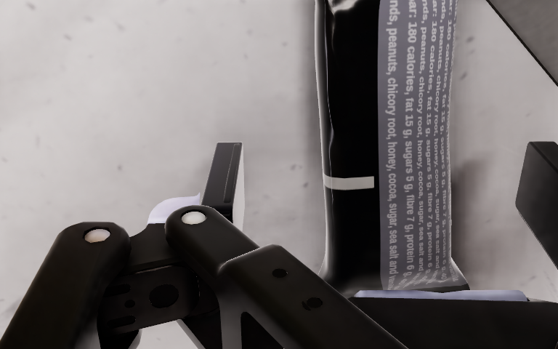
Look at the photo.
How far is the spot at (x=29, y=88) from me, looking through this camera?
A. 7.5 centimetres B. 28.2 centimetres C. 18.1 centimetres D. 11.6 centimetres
C

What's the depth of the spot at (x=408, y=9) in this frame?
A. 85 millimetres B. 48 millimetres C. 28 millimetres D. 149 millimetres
D

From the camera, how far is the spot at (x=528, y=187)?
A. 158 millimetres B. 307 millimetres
A

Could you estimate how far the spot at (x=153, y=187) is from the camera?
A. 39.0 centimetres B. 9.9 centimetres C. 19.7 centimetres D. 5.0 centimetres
C

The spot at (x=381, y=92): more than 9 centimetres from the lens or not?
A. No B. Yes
B

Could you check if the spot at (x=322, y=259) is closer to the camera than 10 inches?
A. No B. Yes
B

